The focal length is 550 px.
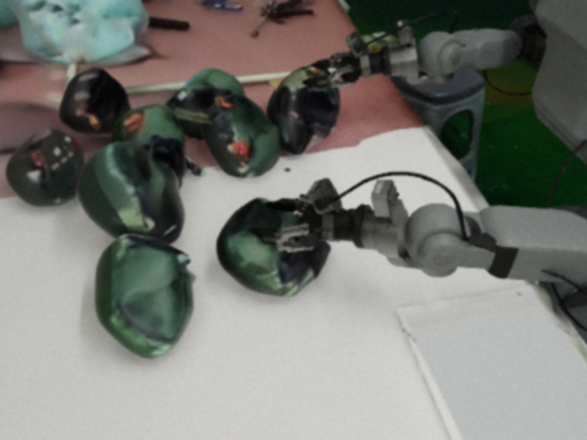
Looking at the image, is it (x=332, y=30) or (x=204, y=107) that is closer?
(x=204, y=107)

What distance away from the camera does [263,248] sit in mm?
881

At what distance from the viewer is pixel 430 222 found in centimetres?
76.5

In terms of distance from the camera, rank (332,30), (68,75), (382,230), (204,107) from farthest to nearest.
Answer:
(332,30), (68,75), (204,107), (382,230)

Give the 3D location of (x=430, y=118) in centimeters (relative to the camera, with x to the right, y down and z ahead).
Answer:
(47.5, -35.4, 188.6)

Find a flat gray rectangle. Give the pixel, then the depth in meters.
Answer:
(536,414), 0.779 meters

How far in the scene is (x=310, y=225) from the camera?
33.83 inches

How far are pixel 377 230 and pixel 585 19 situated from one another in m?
0.537

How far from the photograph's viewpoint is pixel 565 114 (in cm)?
103.8

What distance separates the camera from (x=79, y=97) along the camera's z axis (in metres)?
1.123

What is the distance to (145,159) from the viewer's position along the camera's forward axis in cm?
95.8

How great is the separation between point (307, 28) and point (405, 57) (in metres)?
0.631

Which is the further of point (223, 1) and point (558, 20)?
point (223, 1)

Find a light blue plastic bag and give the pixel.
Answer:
(76, 16)

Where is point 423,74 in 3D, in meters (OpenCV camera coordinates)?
(0.291, -0.328, 1.209)

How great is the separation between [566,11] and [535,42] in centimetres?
37.7

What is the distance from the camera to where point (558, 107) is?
1.053 meters

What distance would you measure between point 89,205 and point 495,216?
641 mm

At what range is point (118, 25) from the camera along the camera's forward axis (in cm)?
152.2
